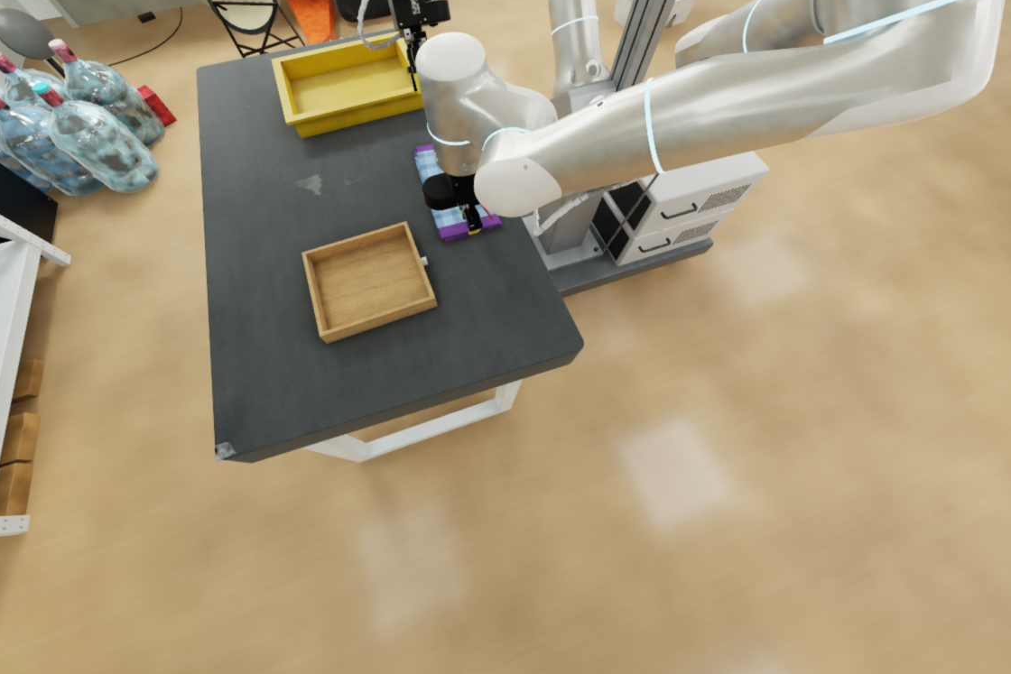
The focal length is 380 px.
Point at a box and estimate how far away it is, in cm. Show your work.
Location: (390, 274)
Edges: (311, 298), (427, 264)
Span in the image = sqrt((427 - 311)^2 + (298 - 264)^2) = 121 px
True span ≈ 24.8 cm
Depth = focal length * true span / span in the image = 380 * 24.8 / 121 = 77.9 cm
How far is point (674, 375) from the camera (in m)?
1.500
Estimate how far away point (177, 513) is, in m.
1.301
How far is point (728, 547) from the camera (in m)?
1.245
